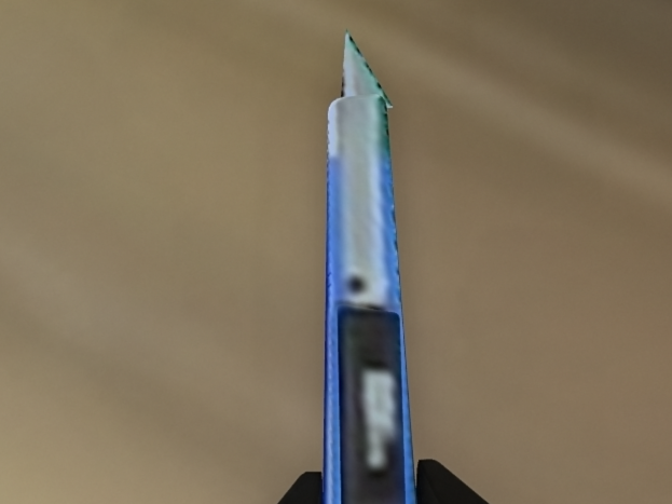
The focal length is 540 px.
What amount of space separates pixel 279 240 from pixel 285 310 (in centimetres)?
1.3

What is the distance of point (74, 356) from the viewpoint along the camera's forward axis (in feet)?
0.305

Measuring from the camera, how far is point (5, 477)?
8.8cm

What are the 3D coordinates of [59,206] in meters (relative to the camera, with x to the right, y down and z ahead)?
(-0.051, -0.008, 0.100)

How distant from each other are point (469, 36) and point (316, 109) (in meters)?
0.034

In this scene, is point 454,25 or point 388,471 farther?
point 454,25

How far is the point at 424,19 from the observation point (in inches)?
4.31

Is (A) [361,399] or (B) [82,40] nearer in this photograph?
(A) [361,399]

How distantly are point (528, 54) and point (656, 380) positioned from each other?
0.066 metres

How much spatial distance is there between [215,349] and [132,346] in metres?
0.014

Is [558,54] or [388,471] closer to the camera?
[388,471]

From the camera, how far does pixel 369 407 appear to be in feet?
0.267

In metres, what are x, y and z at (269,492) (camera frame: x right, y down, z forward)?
(-0.011, 0.040, 0.087)

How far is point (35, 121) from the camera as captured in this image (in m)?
0.104

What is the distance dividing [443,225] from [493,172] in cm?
1.4

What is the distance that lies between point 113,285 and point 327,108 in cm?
5.1

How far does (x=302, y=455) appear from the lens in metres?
0.089

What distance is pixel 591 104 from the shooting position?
0.105 meters

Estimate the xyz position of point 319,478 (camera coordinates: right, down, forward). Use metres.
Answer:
(-0.002, 0.033, 0.078)

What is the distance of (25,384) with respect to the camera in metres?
0.092

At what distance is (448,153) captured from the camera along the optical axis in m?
0.102
